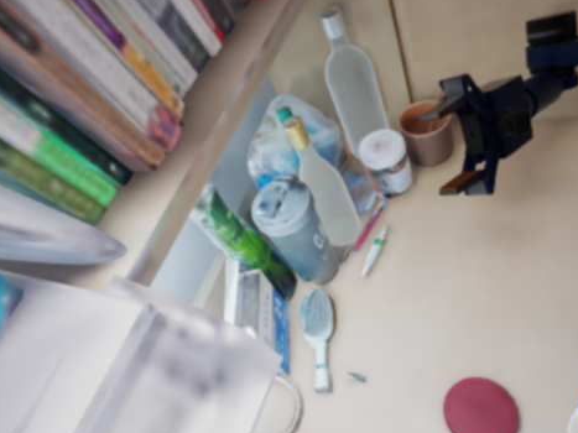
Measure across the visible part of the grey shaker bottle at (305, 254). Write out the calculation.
Real size ≈ 7.3 cm
Opposite edges: (290, 263), (329, 241)
Apparent size = √((329 - 290)² + (263 - 241)²) = 45 px
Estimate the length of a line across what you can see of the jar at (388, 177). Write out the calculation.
Real size ≈ 8.2 cm
Opposite edges: (368, 183), (412, 171)
Apparent size = √((412 - 368)² + (183 - 171)²) = 46 px
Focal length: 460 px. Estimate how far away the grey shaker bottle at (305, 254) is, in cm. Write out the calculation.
Depth = focal length × real size / apparent size = 460 × 7.3 / 45 = 74.6 cm
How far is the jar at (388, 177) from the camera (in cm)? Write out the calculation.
Depth = focal length × real size / apparent size = 460 × 8.2 / 46 = 82.0 cm
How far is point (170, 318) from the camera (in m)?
0.285
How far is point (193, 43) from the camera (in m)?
0.426
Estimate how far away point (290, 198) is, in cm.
67.2
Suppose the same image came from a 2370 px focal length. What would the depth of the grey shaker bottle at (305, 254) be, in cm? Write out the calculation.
Depth = focal length × real size / apparent size = 2370 × 7.3 / 45 = 384.5 cm
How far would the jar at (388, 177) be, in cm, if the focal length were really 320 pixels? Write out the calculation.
Depth = focal length × real size / apparent size = 320 × 8.2 / 46 = 57.0 cm
